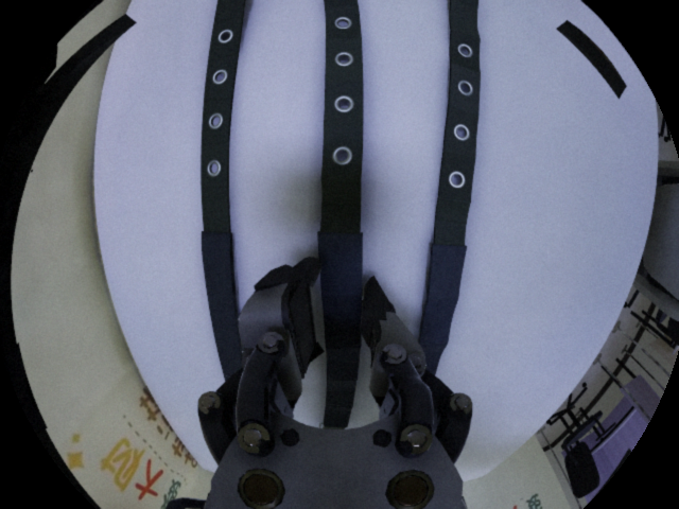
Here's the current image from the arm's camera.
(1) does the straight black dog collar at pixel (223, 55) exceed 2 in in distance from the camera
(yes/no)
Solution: yes
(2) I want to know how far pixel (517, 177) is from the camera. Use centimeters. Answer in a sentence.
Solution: The estimated depth of pixel (517, 177) from the camera is 11.9 cm.
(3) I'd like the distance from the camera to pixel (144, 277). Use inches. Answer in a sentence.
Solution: The range from the camera to pixel (144, 277) is 5.7 in.
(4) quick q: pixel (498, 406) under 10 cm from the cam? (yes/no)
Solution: no
